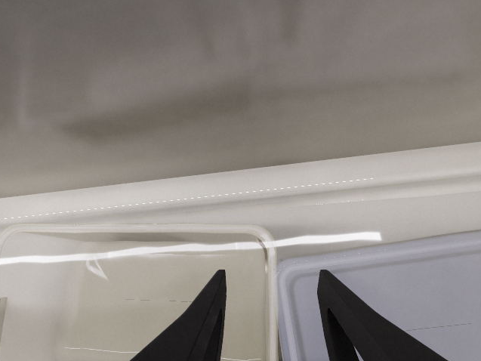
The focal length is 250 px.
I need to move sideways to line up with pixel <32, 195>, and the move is fifteen centimetres to the left.
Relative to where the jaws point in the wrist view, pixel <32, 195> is one centimetre up.
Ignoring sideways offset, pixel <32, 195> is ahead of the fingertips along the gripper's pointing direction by six centimetres.
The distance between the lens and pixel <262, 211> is fifteen centimetres.
